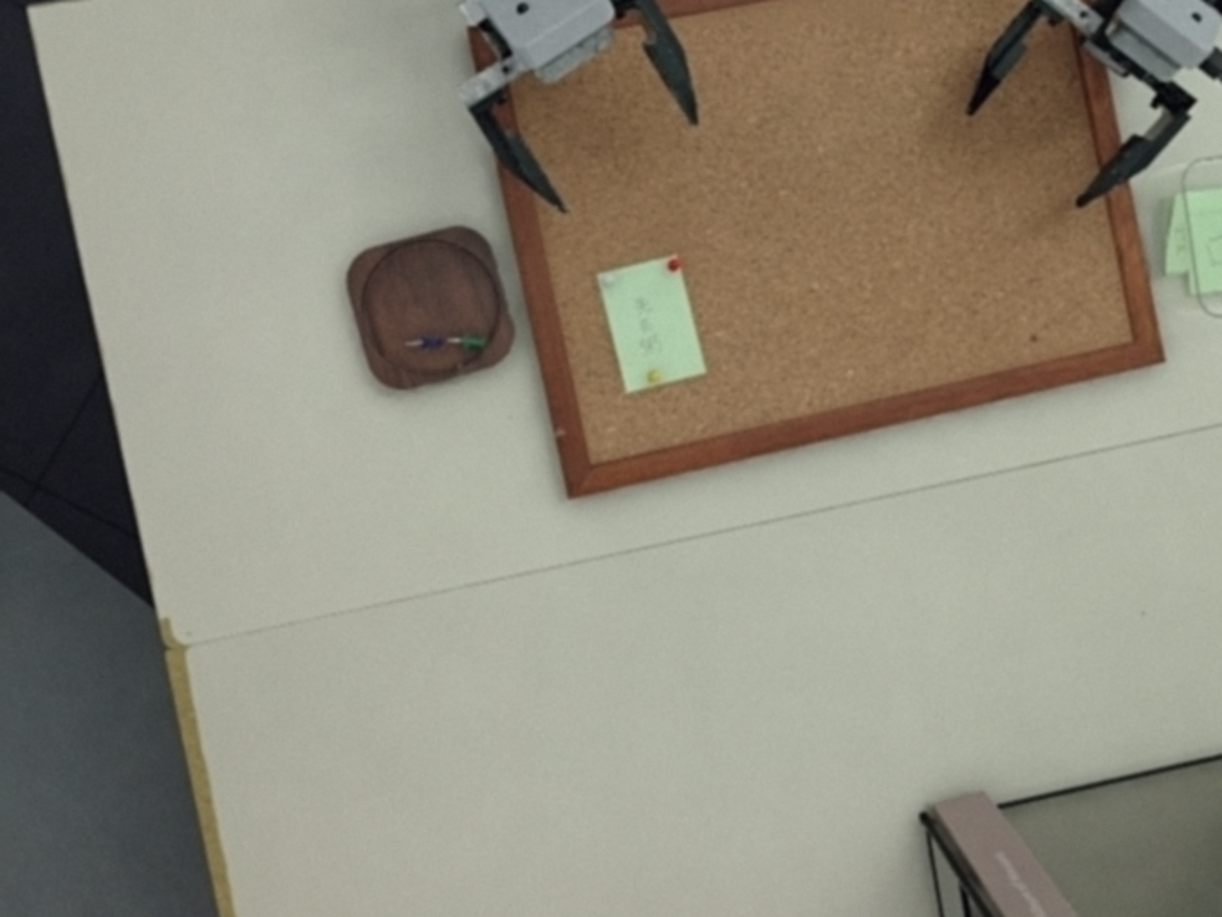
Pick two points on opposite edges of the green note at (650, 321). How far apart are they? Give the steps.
Physical span ~ 7.5 cm
Opposite edges: (636, 265), (666, 382)
Span in the image = sqrt((666 - 636)**2 + (382 - 265)**2) = 121 px
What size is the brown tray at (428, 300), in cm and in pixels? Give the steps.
Physical span ~ 9.1 cm
Opposite edges: (357, 327), (503, 287)
Span in the image = sqrt((503 - 357)**2 + (327 - 287)**2) = 151 px
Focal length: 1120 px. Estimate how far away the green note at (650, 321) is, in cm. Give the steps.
Depth = focal length * physical span / span in the image = 1120 * 7.5 / 121 = 69.4 cm
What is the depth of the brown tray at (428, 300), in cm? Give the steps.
Depth = focal length * physical span / span in the image = 1120 * 9.1 / 151 = 67.5 cm
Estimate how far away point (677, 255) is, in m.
0.702
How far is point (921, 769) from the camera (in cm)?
73.4
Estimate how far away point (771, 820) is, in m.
0.724
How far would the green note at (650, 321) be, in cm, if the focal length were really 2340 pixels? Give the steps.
Depth = focal length * physical span / span in the image = 2340 * 7.5 / 121 = 145.0 cm
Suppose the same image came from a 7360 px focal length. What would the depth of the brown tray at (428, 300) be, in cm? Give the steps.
Depth = focal length * physical span / span in the image = 7360 * 9.1 / 151 = 443.5 cm
